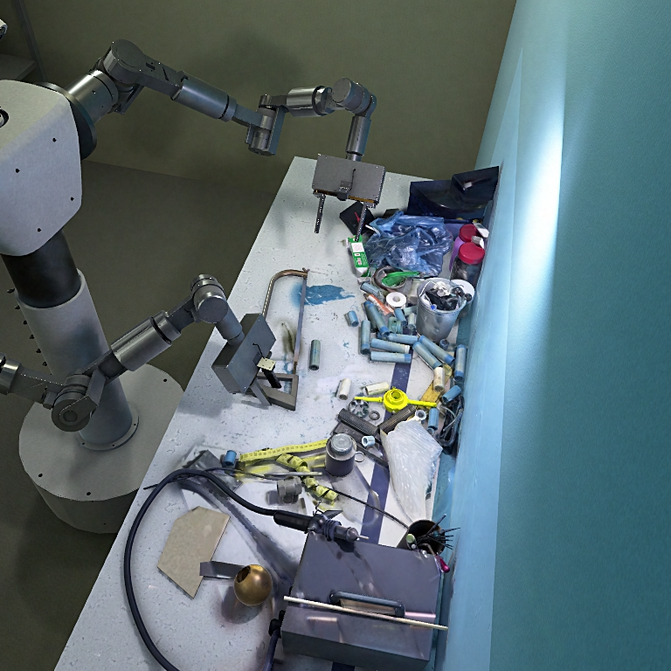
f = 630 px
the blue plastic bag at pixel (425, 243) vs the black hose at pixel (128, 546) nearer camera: black hose
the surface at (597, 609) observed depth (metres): 0.4
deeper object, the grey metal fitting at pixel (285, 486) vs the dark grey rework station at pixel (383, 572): grey metal fitting
